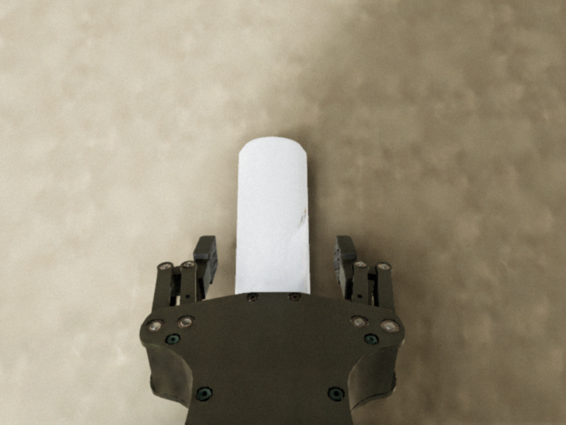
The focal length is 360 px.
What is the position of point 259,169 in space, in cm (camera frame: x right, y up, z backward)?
(-1.2, 2.2, -18.6)

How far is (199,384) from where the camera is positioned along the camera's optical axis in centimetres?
10.1

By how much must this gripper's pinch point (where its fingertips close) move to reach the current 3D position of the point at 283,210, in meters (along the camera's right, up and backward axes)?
(0.004, 0.022, 0.007)

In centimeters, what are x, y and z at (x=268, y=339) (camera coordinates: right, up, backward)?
(-0.5, -4.1, -11.6)

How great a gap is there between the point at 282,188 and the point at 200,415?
0.114 meters

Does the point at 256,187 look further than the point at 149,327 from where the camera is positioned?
Yes

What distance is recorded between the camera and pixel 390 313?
0.416 ft

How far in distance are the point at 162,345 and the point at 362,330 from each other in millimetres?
65

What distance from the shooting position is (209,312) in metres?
0.128

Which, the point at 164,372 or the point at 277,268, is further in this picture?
the point at 277,268

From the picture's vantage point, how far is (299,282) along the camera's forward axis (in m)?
0.175

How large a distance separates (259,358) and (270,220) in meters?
0.080

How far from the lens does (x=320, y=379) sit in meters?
0.102

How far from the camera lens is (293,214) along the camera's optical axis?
0.598 ft

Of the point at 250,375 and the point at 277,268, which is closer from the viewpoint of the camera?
the point at 250,375

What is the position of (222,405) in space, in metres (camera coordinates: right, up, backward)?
(-0.016, -0.051, -0.095)

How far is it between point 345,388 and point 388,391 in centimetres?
3.4

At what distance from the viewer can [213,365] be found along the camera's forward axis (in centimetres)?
10.6

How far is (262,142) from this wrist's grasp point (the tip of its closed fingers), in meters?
0.059

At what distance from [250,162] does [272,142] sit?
0.051 feet

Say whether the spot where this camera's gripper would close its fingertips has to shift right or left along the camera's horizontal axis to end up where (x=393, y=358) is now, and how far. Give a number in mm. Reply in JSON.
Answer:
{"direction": "right", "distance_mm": 40}

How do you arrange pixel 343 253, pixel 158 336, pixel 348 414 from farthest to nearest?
pixel 343 253 > pixel 158 336 > pixel 348 414

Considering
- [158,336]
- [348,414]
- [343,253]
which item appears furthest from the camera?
[343,253]

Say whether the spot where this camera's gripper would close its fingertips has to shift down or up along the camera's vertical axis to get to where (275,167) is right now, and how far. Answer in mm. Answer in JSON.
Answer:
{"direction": "up", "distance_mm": 45}

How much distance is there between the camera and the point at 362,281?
0.150 meters

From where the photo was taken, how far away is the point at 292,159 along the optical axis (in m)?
0.190

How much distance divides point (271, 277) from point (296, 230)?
27 millimetres
